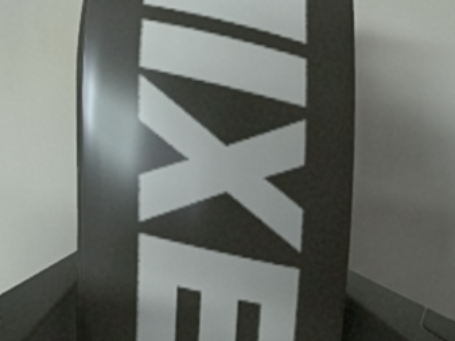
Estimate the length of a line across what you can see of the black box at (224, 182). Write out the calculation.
Physical size ≈ 4.1 cm
Endpoints: (77, 182), (354, 182)
Apparent size = 354 - 77 = 277 px
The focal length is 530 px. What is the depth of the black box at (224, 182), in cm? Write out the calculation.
Distance from the camera = focal length · physical size / apparent size = 530 · 4.1 / 277 = 7.8 cm
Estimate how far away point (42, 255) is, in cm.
17.5
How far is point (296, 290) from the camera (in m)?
0.074
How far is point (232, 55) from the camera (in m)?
0.074
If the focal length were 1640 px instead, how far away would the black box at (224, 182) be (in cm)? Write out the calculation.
Distance from the camera = focal length · physical size / apparent size = 1640 · 4.1 / 277 = 24.3 cm
